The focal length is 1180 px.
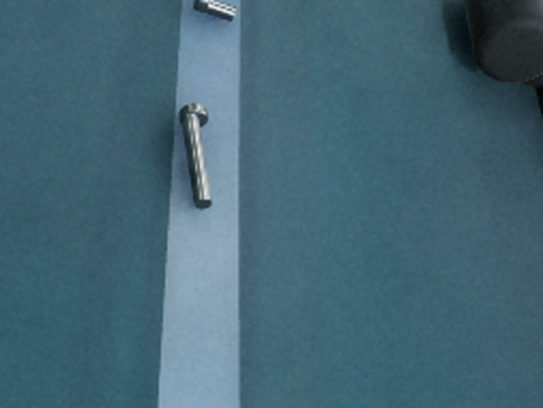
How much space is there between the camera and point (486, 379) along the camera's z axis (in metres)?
0.269

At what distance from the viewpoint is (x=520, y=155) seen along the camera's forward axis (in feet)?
1.097

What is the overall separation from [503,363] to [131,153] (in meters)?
0.099

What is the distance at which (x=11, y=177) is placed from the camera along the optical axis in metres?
0.253

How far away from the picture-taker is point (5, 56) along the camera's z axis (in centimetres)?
27.7

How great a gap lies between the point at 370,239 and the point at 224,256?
1.64 inches

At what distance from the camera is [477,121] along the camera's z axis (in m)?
0.337

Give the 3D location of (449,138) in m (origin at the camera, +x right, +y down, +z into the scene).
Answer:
(0.050, -0.018, 0.326)

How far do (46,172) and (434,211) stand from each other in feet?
0.333

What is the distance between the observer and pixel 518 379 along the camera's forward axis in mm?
274

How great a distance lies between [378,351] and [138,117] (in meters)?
0.079

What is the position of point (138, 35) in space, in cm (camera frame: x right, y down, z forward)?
(-3.4, -4.3, 30.1)

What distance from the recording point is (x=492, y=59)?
346 millimetres

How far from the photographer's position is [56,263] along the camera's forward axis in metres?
0.242

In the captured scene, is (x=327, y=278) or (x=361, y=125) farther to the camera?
(x=361, y=125)
